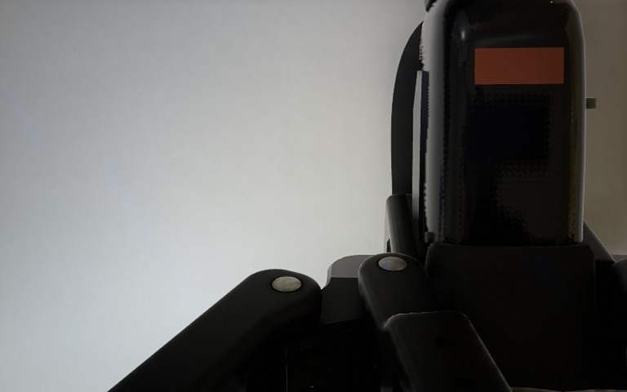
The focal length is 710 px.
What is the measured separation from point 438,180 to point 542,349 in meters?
0.035

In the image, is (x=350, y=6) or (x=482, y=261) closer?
(x=482, y=261)

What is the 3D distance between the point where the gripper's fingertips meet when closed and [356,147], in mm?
66

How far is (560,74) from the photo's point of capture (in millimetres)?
121

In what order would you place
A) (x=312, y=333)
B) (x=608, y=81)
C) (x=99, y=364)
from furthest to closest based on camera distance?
1. (x=99, y=364)
2. (x=608, y=81)
3. (x=312, y=333)

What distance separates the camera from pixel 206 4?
22.1 cm

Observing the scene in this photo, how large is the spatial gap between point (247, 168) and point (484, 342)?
0.397ft

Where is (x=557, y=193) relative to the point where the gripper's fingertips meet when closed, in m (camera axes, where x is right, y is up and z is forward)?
(0.005, 0.008, -0.046)

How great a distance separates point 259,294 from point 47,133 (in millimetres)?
143

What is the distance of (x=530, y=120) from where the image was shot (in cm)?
12.2

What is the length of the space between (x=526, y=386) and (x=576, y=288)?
0.020 meters

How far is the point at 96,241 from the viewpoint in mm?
236

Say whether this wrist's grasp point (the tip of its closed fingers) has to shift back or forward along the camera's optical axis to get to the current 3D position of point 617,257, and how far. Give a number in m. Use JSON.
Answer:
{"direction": "back", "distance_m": 0.031}

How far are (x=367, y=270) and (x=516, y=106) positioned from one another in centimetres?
3.8

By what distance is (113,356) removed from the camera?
24.3cm

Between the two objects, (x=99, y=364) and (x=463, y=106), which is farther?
(x=99, y=364)

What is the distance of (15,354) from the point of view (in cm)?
24.5

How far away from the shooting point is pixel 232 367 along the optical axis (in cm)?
10.0

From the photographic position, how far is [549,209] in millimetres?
124

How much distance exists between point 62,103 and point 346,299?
0.143 meters

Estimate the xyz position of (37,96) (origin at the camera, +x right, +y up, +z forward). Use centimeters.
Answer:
(-8.9, 3.2, 22.9)

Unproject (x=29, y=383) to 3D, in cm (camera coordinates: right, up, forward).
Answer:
(-9.9, -6.5, 24.6)

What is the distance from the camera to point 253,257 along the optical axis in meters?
0.234

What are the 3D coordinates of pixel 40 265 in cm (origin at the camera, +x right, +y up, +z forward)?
(-9.2, -2.3, 23.9)

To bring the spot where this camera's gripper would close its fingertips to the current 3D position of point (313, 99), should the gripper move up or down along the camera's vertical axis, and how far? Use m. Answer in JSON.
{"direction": "up", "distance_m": 0.039}

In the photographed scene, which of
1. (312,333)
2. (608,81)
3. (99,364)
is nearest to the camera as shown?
(312,333)

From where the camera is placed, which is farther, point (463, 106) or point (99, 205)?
point (99, 205)
